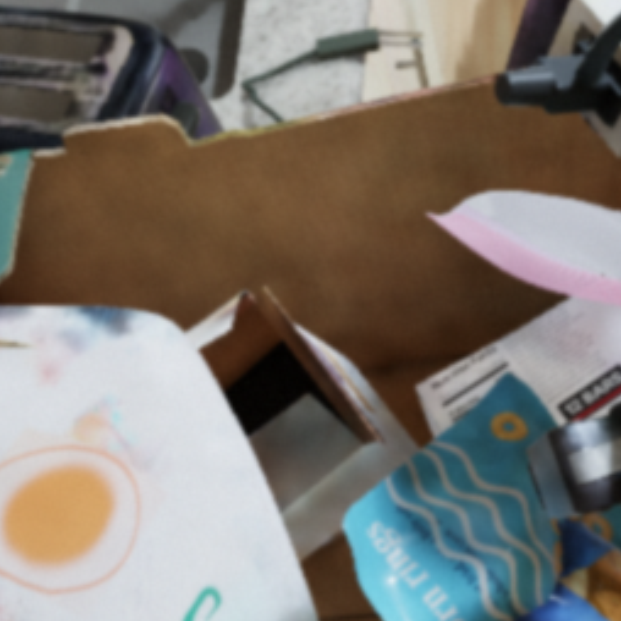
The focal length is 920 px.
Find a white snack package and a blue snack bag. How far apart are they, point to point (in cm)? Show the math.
White snack package: pixel (101, 546), depth: about 35.8 cm
Blue snack bag: pixel (458, 526), depth: about 50.4 cm
Offset in the image plane: about 15.2 cm
Depth offset = 50.4 - 35.8 = 14.6 cm
Straight-line distance = sqrt(offset in the image plane^2 + depth offset^2) = sqrt(15.2^2 + 14.6^2) = 21.1 cm
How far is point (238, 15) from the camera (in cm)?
123.4
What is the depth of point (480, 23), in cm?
200.2
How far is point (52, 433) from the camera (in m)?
0.36
